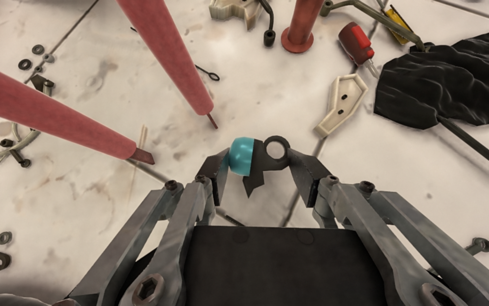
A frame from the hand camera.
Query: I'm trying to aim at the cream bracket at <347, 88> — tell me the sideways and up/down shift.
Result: 10.8 centimeters right and 5.2 centimeters up.
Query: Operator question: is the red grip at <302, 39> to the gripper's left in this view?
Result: No.
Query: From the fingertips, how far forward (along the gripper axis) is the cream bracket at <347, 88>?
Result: Around 6.6 centimeters.
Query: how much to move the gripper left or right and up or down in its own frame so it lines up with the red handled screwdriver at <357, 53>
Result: 12.1 centimeters right and 9.0 centimeters up.
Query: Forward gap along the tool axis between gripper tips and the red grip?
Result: Around 9.9 centimeters.
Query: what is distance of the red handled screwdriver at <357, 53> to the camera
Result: Around 17.1 centimeters.
